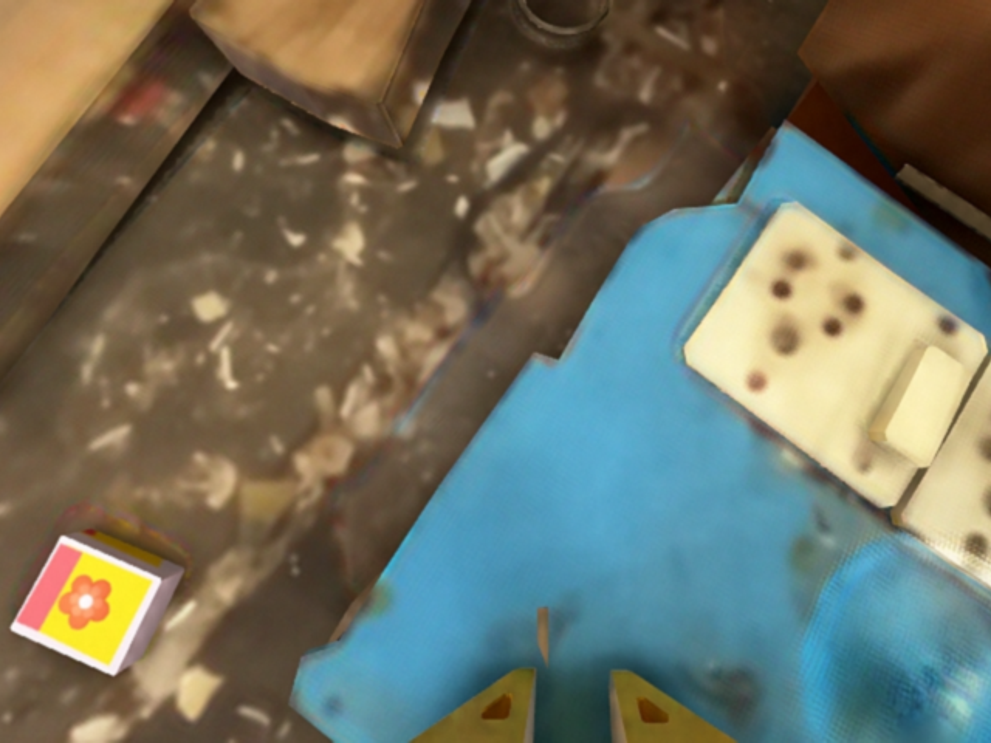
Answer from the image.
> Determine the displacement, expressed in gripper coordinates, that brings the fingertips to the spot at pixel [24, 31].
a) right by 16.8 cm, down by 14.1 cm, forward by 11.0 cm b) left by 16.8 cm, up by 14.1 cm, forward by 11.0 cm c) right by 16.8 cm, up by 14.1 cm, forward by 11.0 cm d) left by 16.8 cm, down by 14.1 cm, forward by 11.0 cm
b)
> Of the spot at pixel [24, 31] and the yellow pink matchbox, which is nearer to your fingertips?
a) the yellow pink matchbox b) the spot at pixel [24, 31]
a)
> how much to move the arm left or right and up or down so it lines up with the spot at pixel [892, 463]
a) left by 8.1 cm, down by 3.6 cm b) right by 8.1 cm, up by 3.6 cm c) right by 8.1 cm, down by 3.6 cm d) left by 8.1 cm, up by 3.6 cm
b)
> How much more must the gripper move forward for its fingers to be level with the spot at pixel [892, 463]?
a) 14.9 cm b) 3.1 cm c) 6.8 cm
b)
